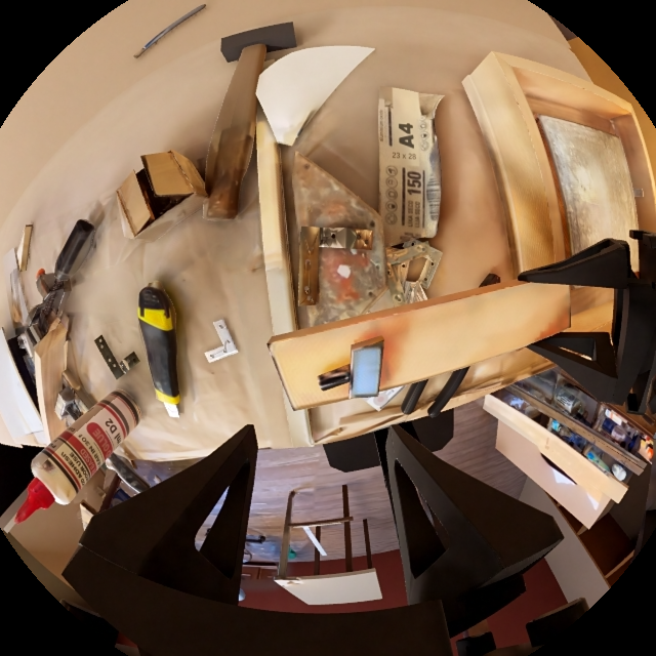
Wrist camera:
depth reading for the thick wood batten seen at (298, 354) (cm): 14.8
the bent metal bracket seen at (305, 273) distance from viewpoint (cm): 20.4
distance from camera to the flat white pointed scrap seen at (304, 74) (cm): 18.0
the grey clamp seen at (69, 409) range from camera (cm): 27.0
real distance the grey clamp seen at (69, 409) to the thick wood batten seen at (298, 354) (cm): 44.2
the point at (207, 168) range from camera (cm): 20.1
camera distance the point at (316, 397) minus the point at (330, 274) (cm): -5.4
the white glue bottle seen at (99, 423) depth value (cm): 21.8
